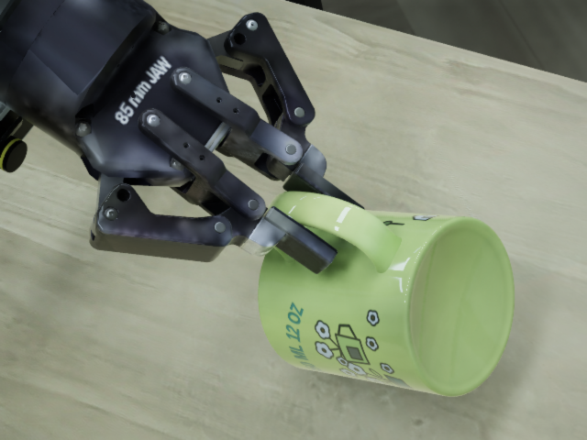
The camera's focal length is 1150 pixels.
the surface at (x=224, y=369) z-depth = 64.6 centimetres
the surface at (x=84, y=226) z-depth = 72.1 centimetres
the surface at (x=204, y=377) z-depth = 64.6 centimetres
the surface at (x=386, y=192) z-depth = 69.9 centimetres
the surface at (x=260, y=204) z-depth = 51.0 centimetres
